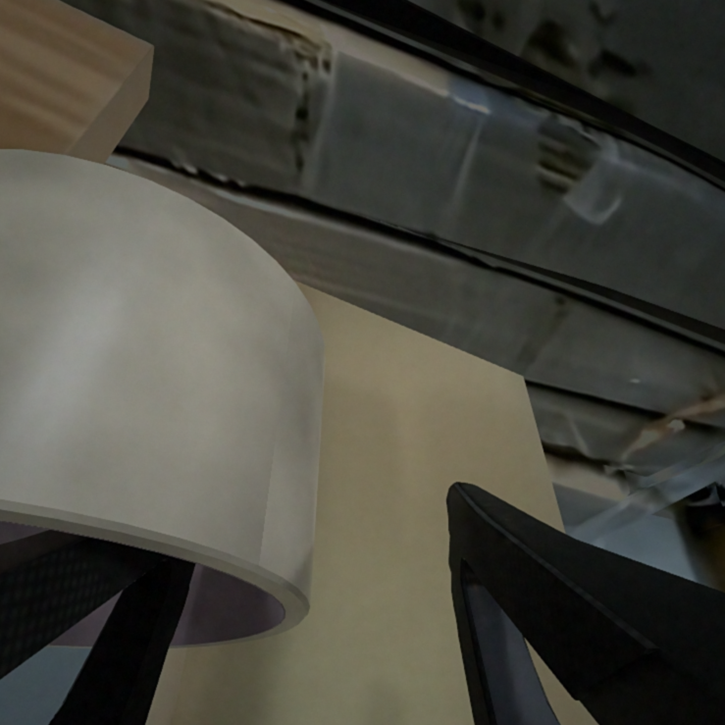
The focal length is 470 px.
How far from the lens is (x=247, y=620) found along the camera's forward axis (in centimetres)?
8.7

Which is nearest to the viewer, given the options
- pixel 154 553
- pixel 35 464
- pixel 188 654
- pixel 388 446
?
pixel 35 464

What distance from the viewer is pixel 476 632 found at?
0.072 meters

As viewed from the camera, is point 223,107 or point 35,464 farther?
point 223,107

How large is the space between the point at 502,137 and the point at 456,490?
1.414ft

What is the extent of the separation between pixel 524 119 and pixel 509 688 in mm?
462

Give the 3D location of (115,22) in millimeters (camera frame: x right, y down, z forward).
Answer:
(-195, -268, 368)

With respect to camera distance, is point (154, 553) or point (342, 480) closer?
point (154, 553)

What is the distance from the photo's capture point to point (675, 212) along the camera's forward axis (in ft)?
1.592

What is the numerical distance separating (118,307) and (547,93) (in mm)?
560

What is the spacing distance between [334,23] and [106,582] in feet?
1.601

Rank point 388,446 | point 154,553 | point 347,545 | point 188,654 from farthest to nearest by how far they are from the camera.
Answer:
point 388,446
point 347,545
point 188,654
point 154,553

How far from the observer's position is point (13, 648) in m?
0.045

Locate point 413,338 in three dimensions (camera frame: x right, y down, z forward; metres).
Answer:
(0.021, -0.009, 0.188)

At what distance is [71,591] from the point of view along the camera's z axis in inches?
2.09

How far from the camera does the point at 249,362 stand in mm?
62

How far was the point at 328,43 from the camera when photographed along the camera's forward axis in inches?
15.12

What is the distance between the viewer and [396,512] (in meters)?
0.137

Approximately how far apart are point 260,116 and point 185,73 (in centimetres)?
6.7

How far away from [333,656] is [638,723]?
90 millimetres

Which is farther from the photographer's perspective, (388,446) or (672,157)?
(672,157)

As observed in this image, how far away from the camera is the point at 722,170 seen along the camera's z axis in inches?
22.42

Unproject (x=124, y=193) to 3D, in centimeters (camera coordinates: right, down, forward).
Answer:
(-3.2, -2.3, 6.2)
